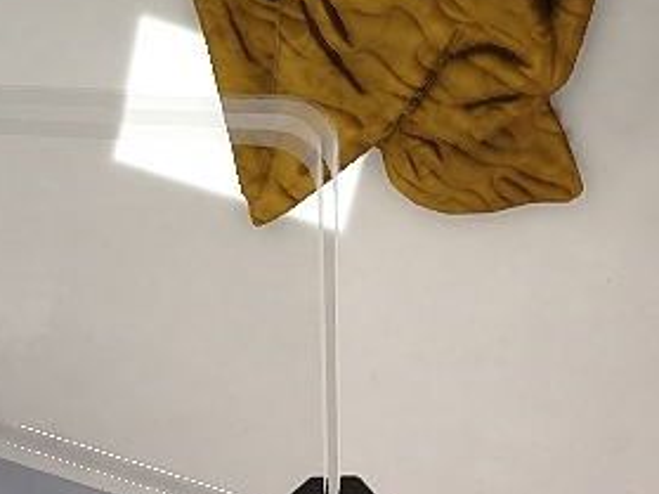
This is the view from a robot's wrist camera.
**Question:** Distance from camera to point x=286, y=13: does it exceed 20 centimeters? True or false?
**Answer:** True.

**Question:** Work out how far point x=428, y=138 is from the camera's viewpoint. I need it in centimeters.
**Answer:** Approx. 36.3 centimeters.

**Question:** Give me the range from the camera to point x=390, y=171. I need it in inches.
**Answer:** Approx. 14.6 inches.

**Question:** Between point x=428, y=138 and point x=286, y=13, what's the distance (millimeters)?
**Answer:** Approx. 62 millimeters.

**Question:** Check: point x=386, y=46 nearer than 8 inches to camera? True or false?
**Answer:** False.

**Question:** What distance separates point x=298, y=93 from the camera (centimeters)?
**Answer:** Approx. 35.0 centimeters.

